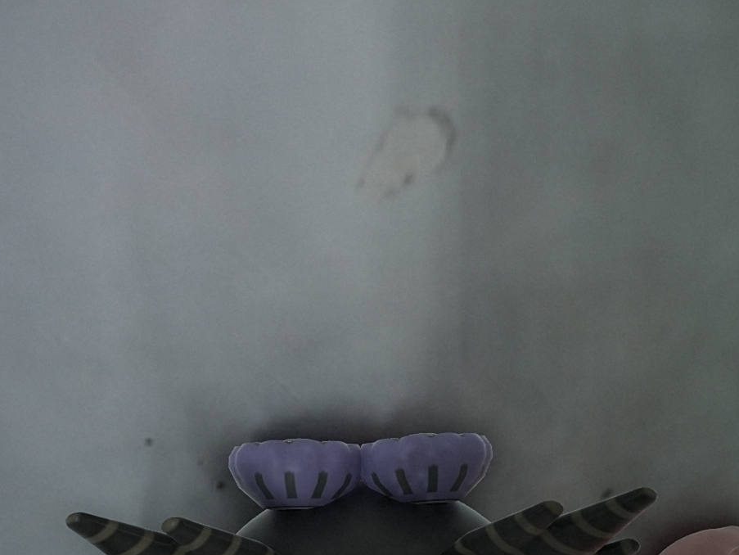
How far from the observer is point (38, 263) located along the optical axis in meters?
0.088

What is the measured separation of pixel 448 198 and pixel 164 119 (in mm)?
28

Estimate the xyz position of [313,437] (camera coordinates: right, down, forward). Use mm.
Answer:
(-6, 18, 107)

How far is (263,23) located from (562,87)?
0.029 m

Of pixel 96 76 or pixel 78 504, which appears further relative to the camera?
pixel 78 504

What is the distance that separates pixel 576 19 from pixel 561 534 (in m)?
0.046

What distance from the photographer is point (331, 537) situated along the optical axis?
0.299ft

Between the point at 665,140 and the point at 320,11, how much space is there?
3.7 centimetres

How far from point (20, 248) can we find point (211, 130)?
0.071ft

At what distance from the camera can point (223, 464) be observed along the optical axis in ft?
0.351

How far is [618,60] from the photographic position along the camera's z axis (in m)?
0.086

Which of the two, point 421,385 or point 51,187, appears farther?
point 421,385

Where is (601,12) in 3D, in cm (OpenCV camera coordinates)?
(2.1, -2.4, 8.3)

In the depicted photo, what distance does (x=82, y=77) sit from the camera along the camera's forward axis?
7.9cm

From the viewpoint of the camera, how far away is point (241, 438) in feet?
0.346

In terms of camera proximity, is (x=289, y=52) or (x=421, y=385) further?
(x=421, y=385)

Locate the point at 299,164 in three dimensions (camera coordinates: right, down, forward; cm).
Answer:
(-0.7, -1.1, 8.7)

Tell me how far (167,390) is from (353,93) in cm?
3.9

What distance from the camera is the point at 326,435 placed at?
0.352 feet

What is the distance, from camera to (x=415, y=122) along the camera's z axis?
0.087 metres

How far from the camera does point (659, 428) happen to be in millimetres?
116
